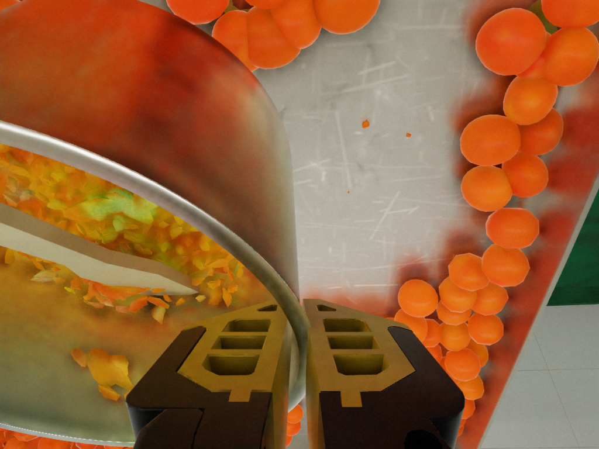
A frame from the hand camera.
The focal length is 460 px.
Prompt: Would you say the spot at pixel column 532, row 425 is behind the orange ball located at column 517, row 100, depth-wise, from the camera's view? True or false?
Response: True

Prompt: So how far away from us is the spot at pixel column 285, row 37 in this picture? Use a full sentence.
Response: The camera sees the spot at pixel column 285, row 37 at a depth of 22.0 centimeters.

Prompt: Please report the distance between the lens and the spot at pixel column 88, row 83. Use a full sentence.
Response: The estimated depth of the spot at pixel column 88, row 83 from the camera is 10.0 centimeters.

Prompt: How far off is the spot at pixel column 4, row 338 from whoever took this picture? Use a full sentence.
Response: Looking through the camera, the spot at pixel column 4, row 338 is about 18.9 centimeters away.

Prompt: Compute the norm of the vector from the spot at pixel column 88, row 83 to the orange ball located at column 517, row 100. Use a full sentence.
Response: The distance from the spot at pixel column 88, row 83 to the orange ball located at column 517, row 100 is 21.7 centimeters.

